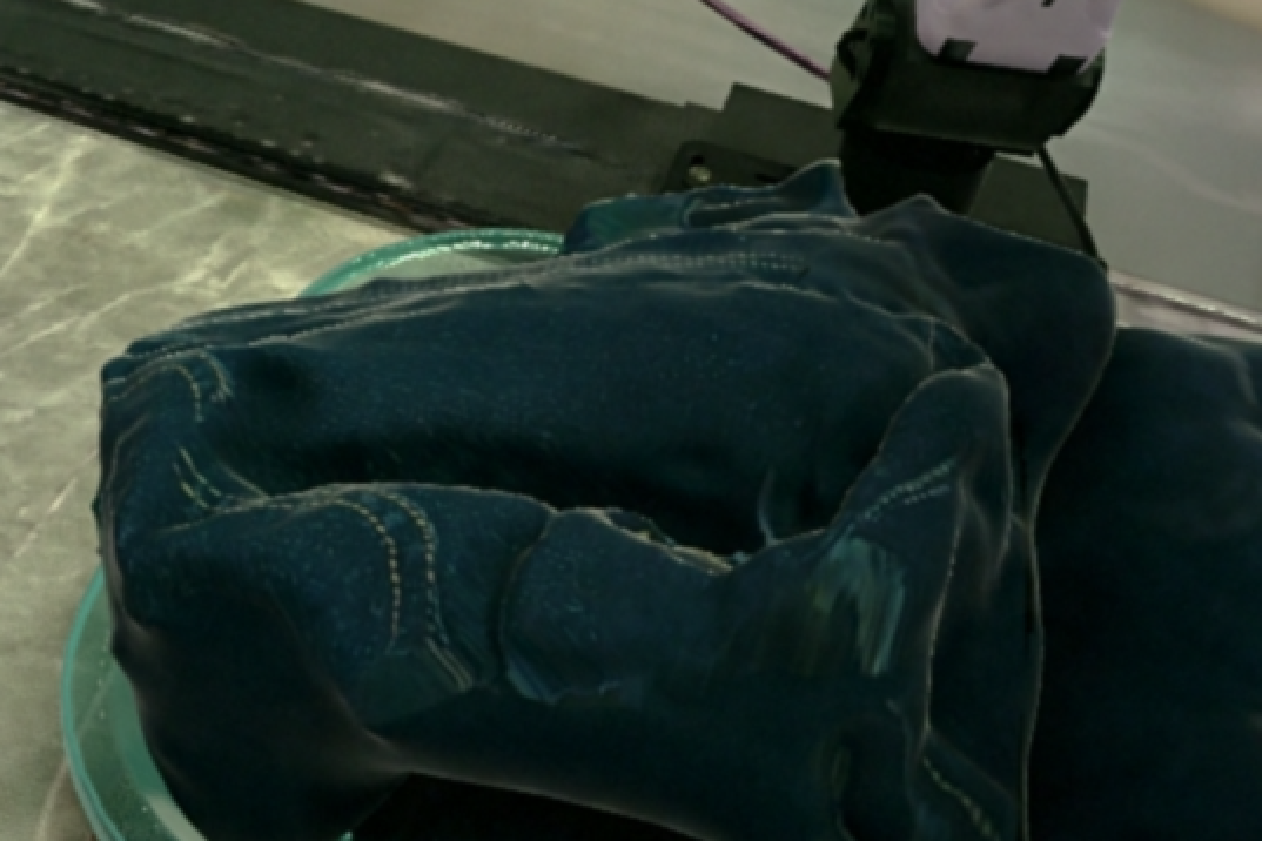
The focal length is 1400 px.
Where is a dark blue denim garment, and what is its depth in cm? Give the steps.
Location: (757, 543)
Edges: (99, 473), (1041, 618)
Apparent size = √((1041 - 99)² + (618 - 473)²) = 953 px
Actual size ≈ 21.3 cm
Distance = focal length × actual size / apparent size = 1400 × 21.3 / 953 = 31.3 cm
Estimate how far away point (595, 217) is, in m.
0.47
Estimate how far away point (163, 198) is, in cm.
59.4
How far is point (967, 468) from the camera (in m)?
0.30
